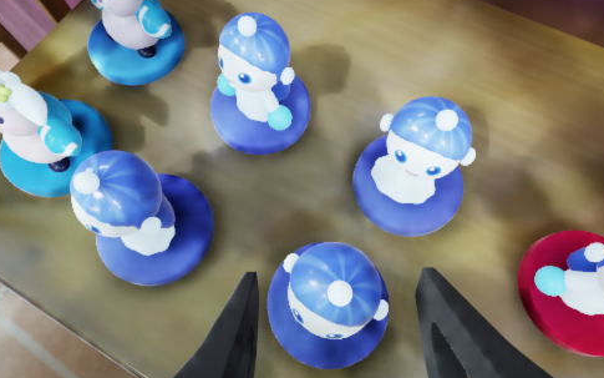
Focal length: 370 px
> In the actual world, the blue hatted figurine near column 340, row 301 is how far from the spot at pixel column 331, row 107? Tell me briefly.
Straight line: 10.6 centimeters.
> Estimate the camera's range to the blue hatted figurine near column 340, row 301. Tell me briefly.
Maybe 8.8 centimeters.
> how far apart the spot at pixel column 537, row 41 and the spot at pixel column 67, row 322
Tell me briefly.
24.4 centimeters or so.
> Tell me which of the spot at pixel column 579, row 5 and the spot at pixel column 254, row 170 is more distant from the lens. Answer in a sentence.
The spot at pixel column 579, row 5 is deeper.
> Please determine whether the spot at pixel column 537, row 41 is closer to the camera than the spot at pixel column 188, row 265. True or false?
False.
> Is the spot at pixel column 67, row 322 in excess of 30 centimeters from the lens? True or false?
False.
